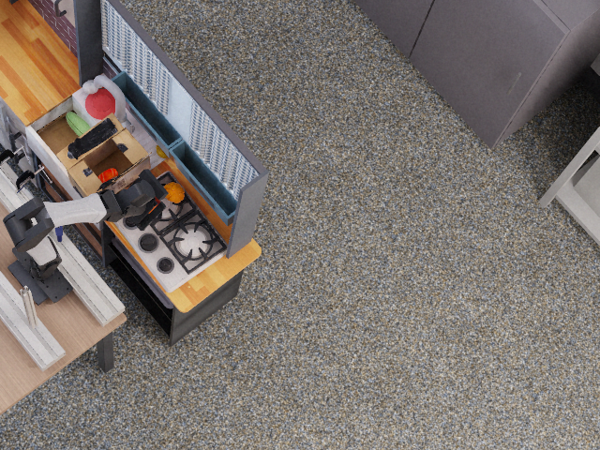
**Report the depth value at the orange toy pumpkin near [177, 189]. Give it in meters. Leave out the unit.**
3.84

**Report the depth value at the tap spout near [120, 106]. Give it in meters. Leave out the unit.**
3.81

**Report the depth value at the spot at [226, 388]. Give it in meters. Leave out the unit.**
4.29

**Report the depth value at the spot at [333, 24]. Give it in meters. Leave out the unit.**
4.78

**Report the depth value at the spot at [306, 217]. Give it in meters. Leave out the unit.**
4.52

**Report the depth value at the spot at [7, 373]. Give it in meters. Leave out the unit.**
3.69

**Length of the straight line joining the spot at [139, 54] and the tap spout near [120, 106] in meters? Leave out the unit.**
0.25

